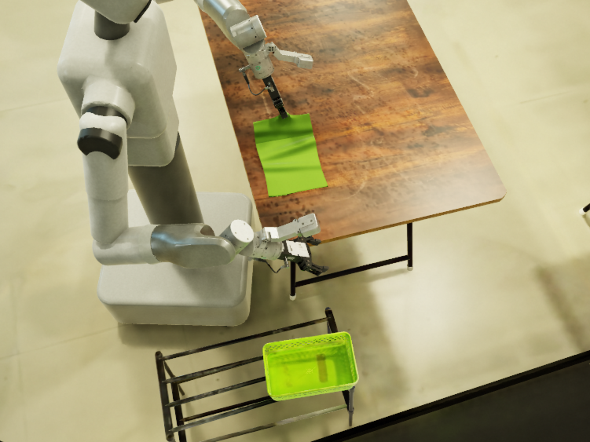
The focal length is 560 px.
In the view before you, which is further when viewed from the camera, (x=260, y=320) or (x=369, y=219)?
(x=260, y=320)

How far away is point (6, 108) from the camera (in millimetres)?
2738

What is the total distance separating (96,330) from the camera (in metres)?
2.169

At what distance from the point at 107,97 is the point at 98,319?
1.242 m

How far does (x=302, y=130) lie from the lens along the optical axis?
170.6cm

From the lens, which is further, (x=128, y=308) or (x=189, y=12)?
(x=189, y=12)

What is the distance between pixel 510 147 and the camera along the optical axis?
264.0 centimetres

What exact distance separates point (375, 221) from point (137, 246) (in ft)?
2.113

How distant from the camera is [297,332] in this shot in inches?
85.07

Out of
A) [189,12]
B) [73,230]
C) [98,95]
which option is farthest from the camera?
[189,12]

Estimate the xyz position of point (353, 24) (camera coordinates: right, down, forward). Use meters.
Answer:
(0.202, -0.666, 1.973)

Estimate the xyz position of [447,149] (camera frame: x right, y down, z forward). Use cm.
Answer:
(46.2, -21.4, 169.8)

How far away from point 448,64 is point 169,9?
58.47 inches

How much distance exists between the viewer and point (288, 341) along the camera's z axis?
5.429 feet

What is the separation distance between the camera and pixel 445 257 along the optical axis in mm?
2331

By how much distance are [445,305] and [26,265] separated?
66.56 inches

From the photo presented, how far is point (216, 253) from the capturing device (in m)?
1.199

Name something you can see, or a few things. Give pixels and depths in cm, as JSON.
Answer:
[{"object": "green plastic basket", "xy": [306, 363], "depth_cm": 169.1}, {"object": "green cloth", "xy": [295, 149], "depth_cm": 168.5}, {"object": "black metal rack", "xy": [166, 408], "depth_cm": 163.4}]
